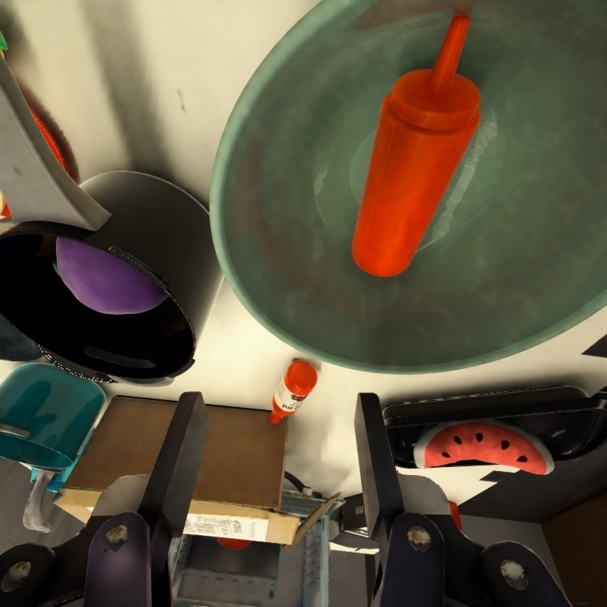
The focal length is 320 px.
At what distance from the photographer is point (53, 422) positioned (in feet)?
1.124

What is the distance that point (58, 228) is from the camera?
0.141 m

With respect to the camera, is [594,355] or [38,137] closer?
[38,137]

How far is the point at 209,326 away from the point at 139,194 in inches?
5.99

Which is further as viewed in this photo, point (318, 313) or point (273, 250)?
point (318, 313)

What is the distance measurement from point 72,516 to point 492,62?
182.8 centimetres

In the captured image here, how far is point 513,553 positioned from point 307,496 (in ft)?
1.630

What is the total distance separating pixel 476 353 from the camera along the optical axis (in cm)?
17.1

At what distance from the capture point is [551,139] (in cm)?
13.7

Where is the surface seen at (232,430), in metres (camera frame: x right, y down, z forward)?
(-0.087, 0.155, 0.393)

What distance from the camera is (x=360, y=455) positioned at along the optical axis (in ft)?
0.353

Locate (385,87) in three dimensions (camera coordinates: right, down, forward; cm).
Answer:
(3.7, -9.9, 14.7)

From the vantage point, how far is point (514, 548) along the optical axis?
71mm

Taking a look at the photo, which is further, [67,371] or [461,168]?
[67,371]

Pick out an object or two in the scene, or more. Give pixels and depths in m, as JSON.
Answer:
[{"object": "plush watermelon slice", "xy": [512, 445], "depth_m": 0.333}, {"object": "red bottle", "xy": [436, 136], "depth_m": 0.110}]

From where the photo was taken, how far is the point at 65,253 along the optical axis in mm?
166

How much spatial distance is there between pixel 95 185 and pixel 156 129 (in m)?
0.047

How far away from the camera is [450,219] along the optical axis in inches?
7.50
